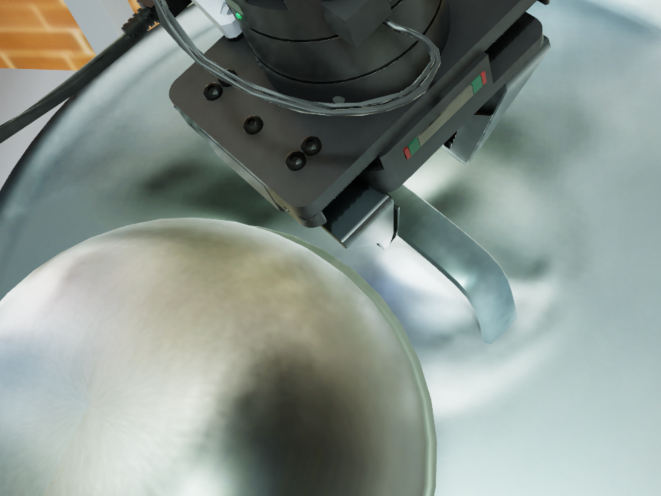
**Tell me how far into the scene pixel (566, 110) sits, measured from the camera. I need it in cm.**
41.1

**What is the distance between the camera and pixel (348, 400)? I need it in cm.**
31.1

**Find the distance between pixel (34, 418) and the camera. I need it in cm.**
30.7

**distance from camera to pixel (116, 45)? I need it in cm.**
31.2

